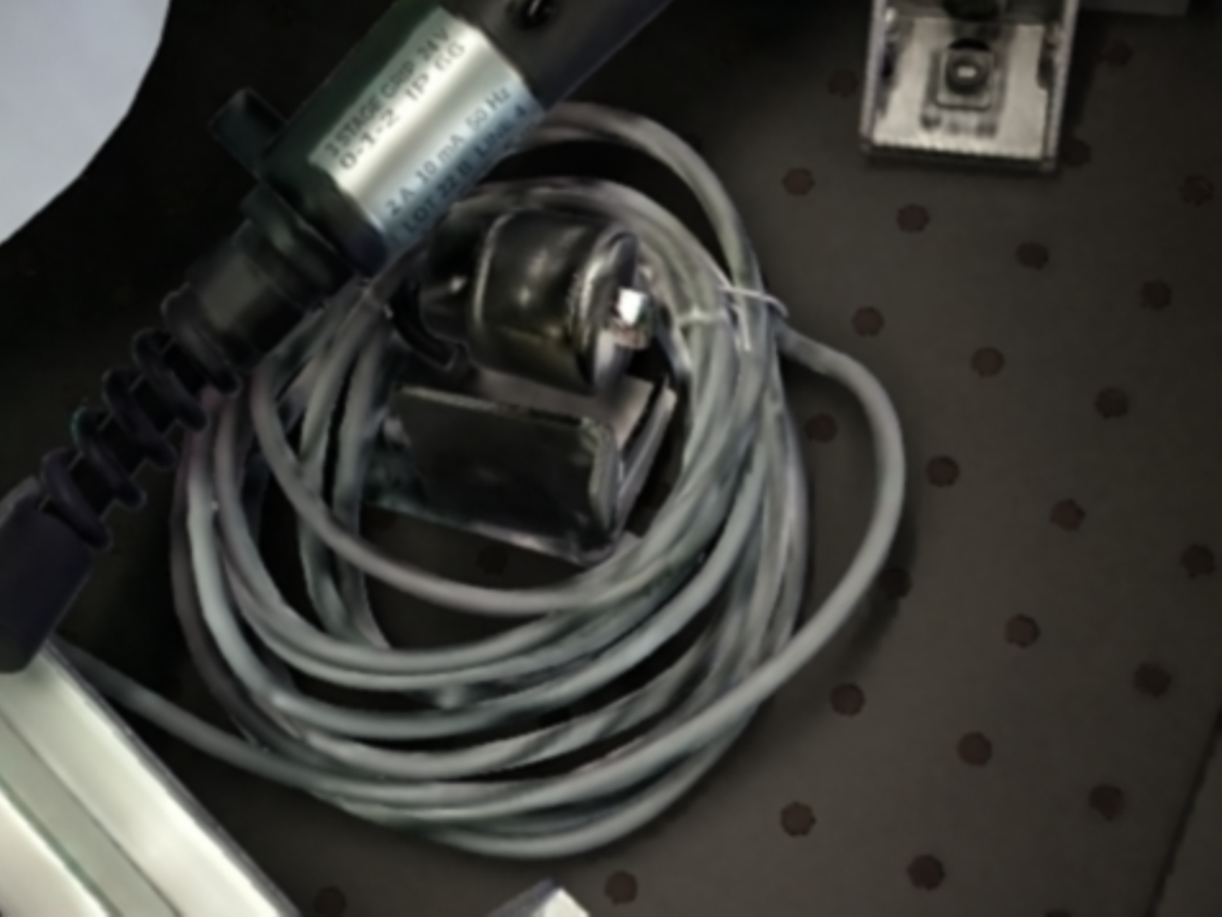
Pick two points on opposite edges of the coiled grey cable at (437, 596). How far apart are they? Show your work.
Real span: about 13.9 cm
Edge pixels: (231, 763), (786, 316)
Span in pixels = sqrt((786 - 231)^2 + (763 - 316)^2) = 713 px
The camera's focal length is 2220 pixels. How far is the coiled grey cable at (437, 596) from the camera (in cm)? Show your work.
Distance = focal length * real span / span in pixels = 2220 * 13.9 / 713 = 43.3 cm
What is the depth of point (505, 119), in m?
0.425
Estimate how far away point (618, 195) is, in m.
0.455
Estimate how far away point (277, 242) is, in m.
0.422
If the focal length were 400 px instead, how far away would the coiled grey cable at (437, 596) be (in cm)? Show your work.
Distance = focal length * real span / span in pixels = 400 * 13.9 / 713 = 7.8 cm
